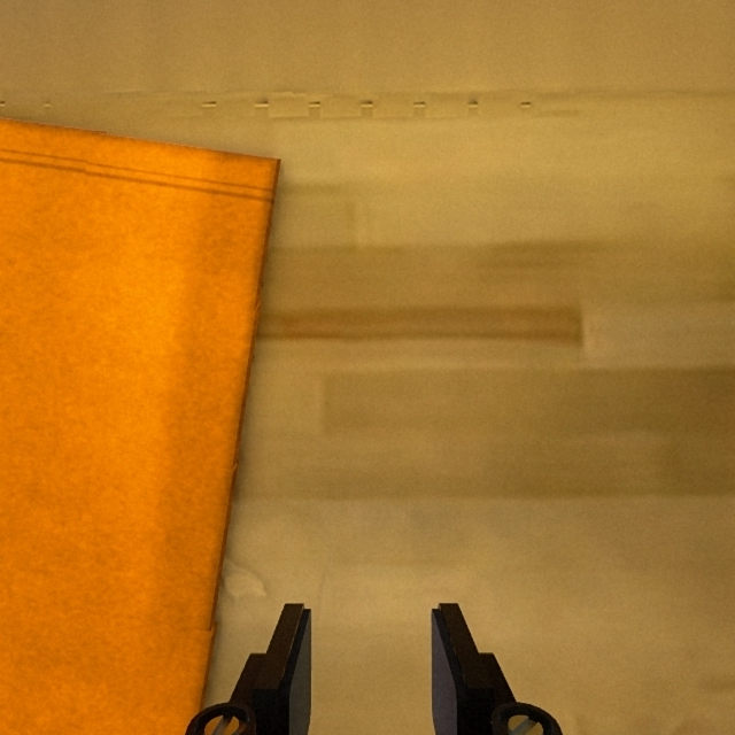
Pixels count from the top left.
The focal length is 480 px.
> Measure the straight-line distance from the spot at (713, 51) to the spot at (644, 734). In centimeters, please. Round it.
Just about 30cm.
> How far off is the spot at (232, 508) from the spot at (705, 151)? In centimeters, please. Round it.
26cm or so.
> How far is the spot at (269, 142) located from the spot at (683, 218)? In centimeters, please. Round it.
Just about 18cm.
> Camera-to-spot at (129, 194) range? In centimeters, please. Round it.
21cm or so.
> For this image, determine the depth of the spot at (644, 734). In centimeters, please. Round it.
Somewhere near 21cm.
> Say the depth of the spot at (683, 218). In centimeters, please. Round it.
Close to 21cm.
